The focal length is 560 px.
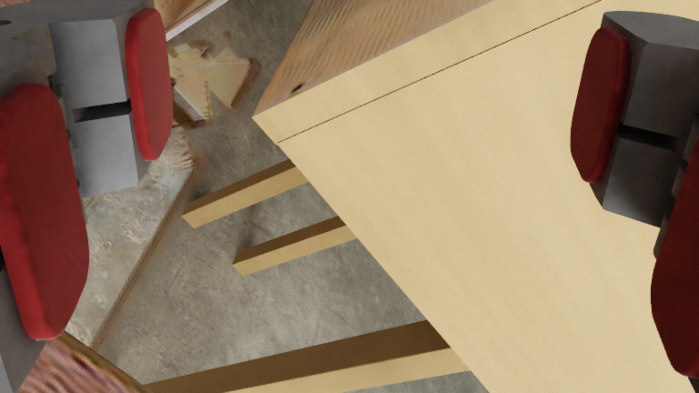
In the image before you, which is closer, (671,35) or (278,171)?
(671,35)

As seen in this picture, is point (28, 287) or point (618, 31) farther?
point (618, 31)

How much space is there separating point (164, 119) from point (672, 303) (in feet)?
0.359

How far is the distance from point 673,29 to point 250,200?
112.9 centimetres

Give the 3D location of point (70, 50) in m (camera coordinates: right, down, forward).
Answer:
(-0.050, -0.026, 0.101)

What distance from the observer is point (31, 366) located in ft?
0.227

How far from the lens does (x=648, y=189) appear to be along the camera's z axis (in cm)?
10.8

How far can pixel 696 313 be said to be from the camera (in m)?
0.066

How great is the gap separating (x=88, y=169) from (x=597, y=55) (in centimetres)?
11.0

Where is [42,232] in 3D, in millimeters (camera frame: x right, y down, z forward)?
(-37, 4, 67)

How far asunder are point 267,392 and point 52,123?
69.7 cm

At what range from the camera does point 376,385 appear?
656 mm

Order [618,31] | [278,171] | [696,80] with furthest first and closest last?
[278,171] → [618,31] → [696,80]

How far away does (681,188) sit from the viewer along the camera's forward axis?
0.077m

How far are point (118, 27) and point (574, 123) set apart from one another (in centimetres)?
10.5

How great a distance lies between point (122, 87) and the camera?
0.109m

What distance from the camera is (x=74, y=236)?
79mm

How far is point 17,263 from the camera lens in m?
0.063

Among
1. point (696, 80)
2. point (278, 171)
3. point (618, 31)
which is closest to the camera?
point (696, 80)

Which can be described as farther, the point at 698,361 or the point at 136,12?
the point at 136,12

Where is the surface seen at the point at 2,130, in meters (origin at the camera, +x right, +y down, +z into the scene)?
(-0.036, -0.007, 0.059)

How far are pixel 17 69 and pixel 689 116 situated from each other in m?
0.106

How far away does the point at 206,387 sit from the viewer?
767mm
